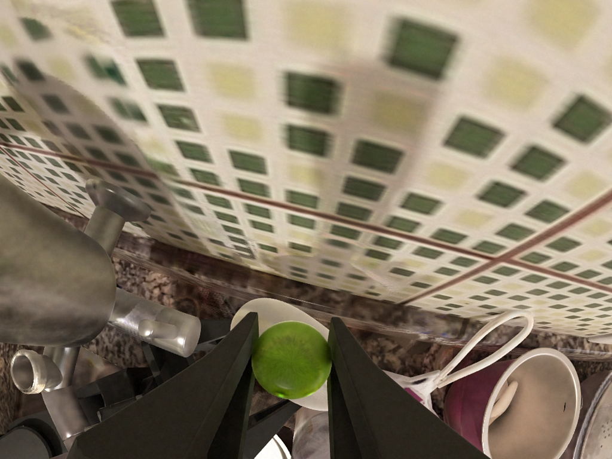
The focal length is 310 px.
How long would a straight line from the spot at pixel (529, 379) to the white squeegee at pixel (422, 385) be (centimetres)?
13.8 cm.
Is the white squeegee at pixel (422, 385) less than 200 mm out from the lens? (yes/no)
No.
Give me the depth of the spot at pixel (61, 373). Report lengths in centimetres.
12.6 cm.
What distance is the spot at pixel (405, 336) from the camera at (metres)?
0.301 m.
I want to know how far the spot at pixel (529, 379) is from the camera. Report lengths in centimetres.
25.4 cm.
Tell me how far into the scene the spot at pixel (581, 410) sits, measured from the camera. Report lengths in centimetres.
23.1 cm.
